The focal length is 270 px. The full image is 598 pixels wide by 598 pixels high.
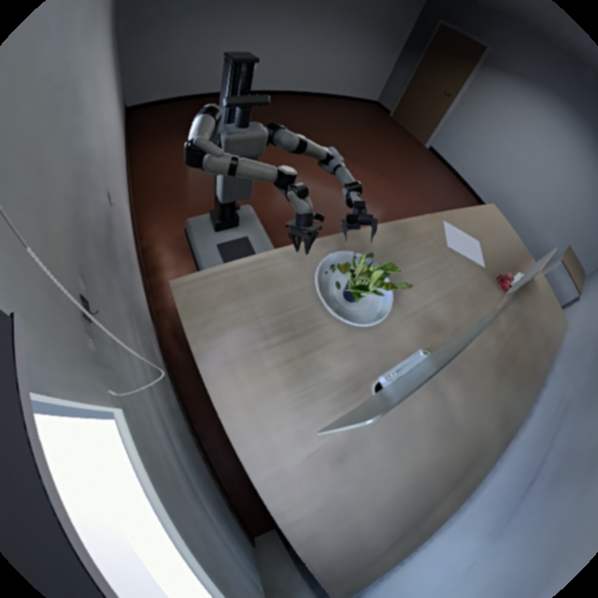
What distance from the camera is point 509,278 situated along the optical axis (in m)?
1.240

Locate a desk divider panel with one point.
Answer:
(403, 371)

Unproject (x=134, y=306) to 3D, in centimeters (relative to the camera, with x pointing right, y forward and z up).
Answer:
(-66.7, 95.3, -2.8)

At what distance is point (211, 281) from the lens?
84.1cm

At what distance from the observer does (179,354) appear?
1.370 m

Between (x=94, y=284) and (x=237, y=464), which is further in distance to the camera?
(x=237, y=464)

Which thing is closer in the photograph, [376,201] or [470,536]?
[470,536]

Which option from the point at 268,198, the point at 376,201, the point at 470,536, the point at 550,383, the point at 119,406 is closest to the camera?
the point at 119,406

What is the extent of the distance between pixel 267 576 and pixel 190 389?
997mm

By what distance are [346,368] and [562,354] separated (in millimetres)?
1685

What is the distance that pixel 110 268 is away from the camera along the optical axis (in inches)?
28.73

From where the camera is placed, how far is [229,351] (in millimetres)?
756

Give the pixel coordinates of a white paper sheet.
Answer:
[475,251]

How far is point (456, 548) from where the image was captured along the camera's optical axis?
1.601ft

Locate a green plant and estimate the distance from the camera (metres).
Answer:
(357,286), 0.747 metres

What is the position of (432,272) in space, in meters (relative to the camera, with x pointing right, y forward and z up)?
(0.606, 1.124, 0.121)

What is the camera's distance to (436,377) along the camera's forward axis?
0.883 meters

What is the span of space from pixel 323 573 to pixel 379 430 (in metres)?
0.502

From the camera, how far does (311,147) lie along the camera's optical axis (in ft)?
3.430

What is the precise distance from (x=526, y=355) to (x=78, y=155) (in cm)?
208.2
